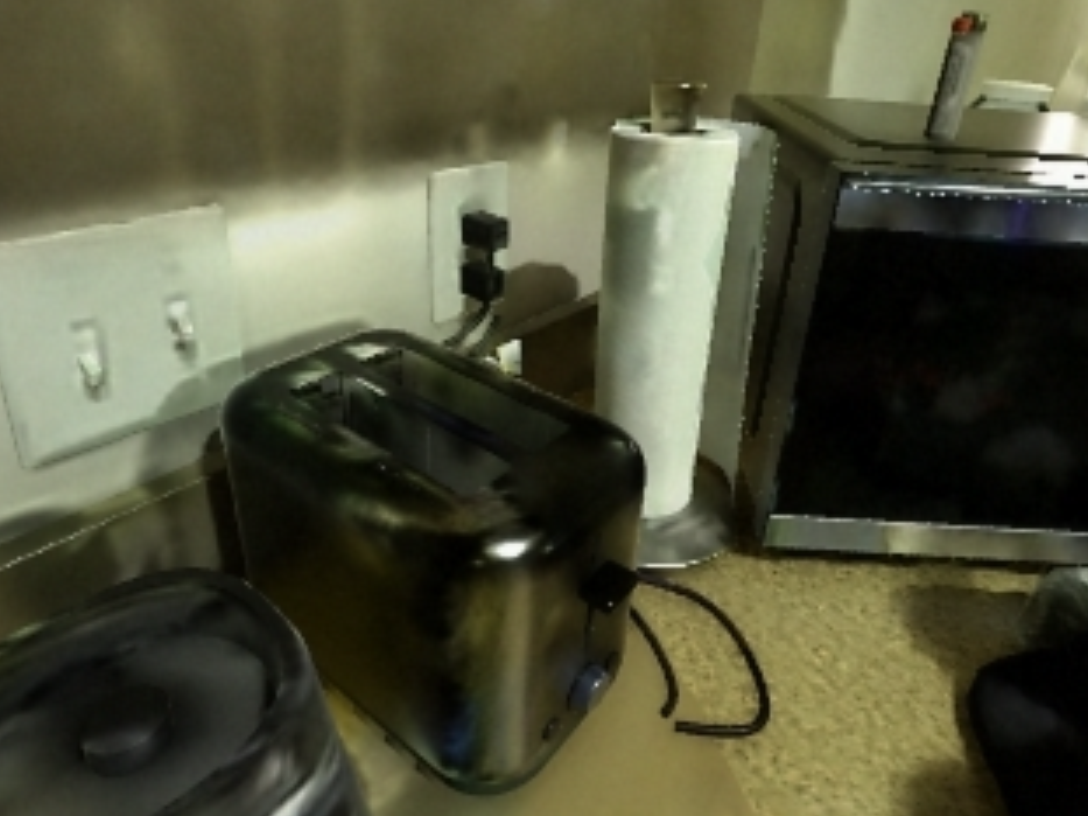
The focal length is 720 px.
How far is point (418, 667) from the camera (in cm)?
34.6
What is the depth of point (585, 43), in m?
0.615
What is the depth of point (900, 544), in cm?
52.7
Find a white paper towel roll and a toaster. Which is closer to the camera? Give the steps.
White paper towel roll: pixel (648, 383), depth ≈ 50.0 cm
Toaster: pixel (432, 502), depth ≈ 32.7 cm
Comparison: 32.7 < 50.0
Answer: toaster
